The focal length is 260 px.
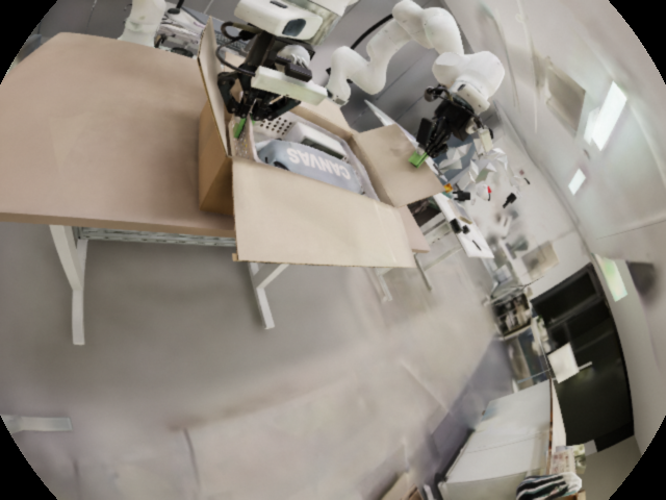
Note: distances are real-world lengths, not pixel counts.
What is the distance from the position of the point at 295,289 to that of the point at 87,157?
1.381m

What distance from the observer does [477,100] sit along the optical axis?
1.273ft

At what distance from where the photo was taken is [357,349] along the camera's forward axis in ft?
5.252

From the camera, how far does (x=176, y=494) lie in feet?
1.717

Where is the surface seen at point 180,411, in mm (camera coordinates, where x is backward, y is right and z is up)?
(-760, -615, -653)

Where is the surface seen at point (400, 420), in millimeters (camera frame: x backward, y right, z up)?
(-1469, 467, -1184)

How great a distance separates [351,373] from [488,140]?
4.732 feet

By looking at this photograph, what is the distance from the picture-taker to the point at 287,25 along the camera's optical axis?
17.9 cm

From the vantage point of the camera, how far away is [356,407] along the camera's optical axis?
4.353 feet

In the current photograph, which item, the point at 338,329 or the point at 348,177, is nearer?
the point at 348,177

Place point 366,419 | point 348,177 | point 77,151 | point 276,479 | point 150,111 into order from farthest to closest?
point 366,419 → point 276,479 → point 348,177 → point 150,111 → point 77,151

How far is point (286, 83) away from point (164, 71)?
462mm

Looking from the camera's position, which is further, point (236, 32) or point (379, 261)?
point (236, 32)

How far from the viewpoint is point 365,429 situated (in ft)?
4.162

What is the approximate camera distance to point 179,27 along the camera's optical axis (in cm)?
73.1

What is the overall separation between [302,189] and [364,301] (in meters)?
1.697

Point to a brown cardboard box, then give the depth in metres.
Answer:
[256, 201], 0.256 metres

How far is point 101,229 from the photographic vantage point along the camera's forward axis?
0.780 metres
